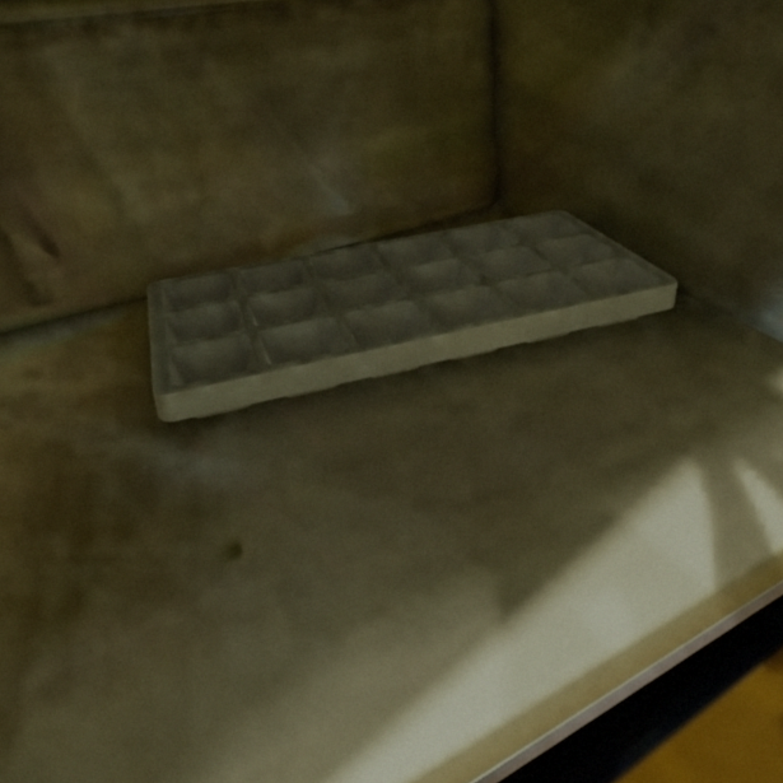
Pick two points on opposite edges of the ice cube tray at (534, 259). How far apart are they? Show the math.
Actual span ≈ 25.1 cm
Edge pixels: (150, 354), (654, 265)
Apparent span = sqrt((654 - 150)^2 + (354 - 265)^2) = 512 px
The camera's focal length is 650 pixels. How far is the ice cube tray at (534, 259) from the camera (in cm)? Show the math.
Depth = focal length * actual span / apparent span = 650 * 25.1 / 512 = 31.9 cm
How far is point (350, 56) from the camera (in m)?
0.385
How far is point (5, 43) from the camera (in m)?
0.308
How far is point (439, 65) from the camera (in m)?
0.412
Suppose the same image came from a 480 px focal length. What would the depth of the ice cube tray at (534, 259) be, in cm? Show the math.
Depth = focal length * actual span / apparent span = 480 * 25.1 / 512 = 23.5 cm
